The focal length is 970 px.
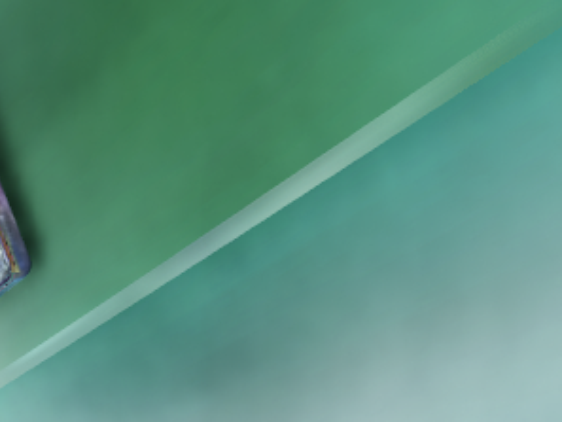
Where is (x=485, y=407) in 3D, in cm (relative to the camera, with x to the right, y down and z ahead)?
(4.8, 4.7, 22.9)

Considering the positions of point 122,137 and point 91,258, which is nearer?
point 122,137

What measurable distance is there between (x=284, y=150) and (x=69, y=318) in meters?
0.125

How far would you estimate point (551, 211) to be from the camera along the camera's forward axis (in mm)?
211

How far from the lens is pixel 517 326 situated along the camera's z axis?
22.0 centimetres

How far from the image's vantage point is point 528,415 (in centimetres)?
22.2

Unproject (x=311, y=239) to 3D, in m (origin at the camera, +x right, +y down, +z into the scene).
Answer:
(0.008, 0.008, 0.259)

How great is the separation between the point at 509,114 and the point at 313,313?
7.9 cm

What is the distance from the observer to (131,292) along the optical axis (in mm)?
316

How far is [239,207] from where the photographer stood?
27.6 centimetres

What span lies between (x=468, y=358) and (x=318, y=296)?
47mm

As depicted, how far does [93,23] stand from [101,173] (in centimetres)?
4.7

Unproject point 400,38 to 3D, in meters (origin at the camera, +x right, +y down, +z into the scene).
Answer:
(0.027, -0.040, 0.231)

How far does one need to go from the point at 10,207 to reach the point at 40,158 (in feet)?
0.090

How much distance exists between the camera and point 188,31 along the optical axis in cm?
27.9

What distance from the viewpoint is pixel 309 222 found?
0.258m

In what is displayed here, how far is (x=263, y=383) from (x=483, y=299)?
3.17 inches

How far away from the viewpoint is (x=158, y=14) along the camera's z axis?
0.939ft

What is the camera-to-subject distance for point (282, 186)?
10.35 inches
